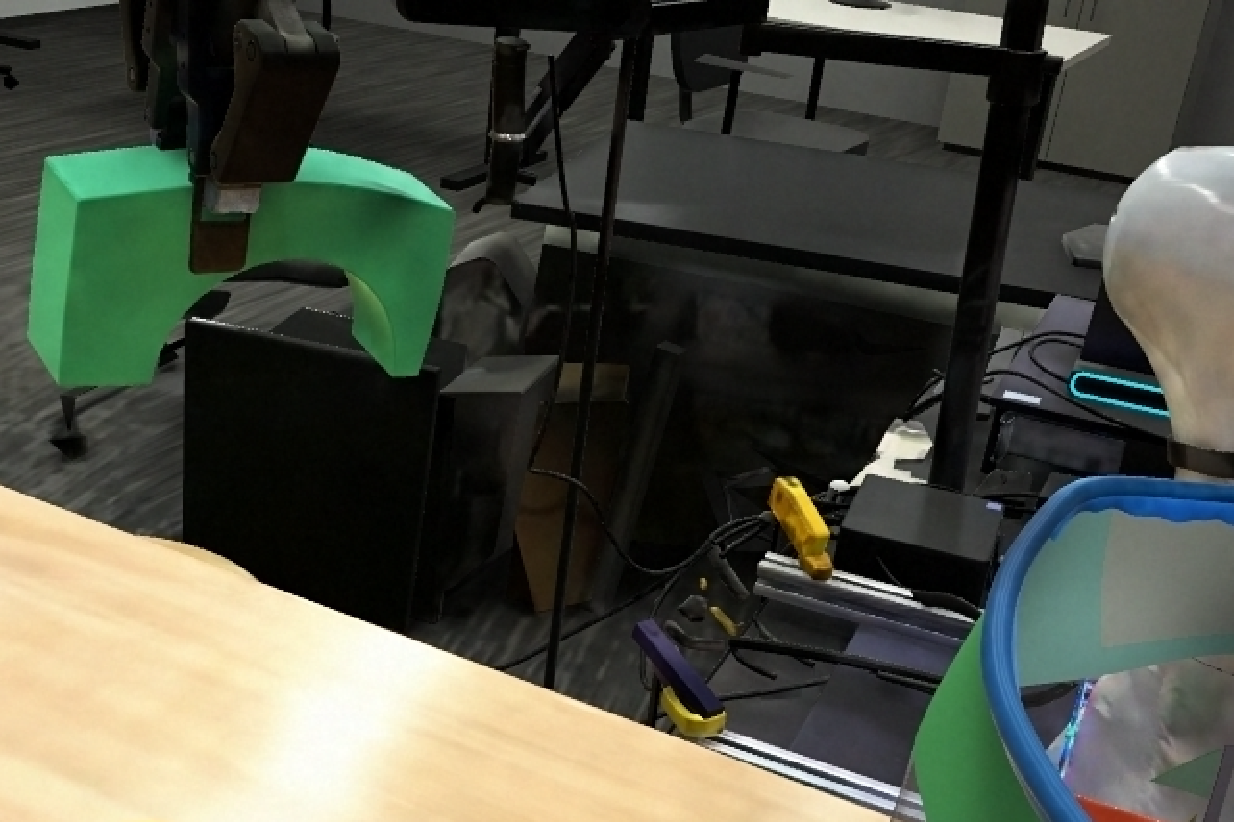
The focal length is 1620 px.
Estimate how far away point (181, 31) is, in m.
0.522
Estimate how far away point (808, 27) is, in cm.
125.8
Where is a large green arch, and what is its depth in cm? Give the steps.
Location: (79, 331)
Opposite edges: (133, 148), (133, 383)
Apparent size = 383 − 148 = 235 px
Real size ≈ 8.2 cm
Depth = focal length × real size ÷ apparent size = 1620 × 8.2 ÷ 235 = 56.5 cm
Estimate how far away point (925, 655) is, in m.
1.121
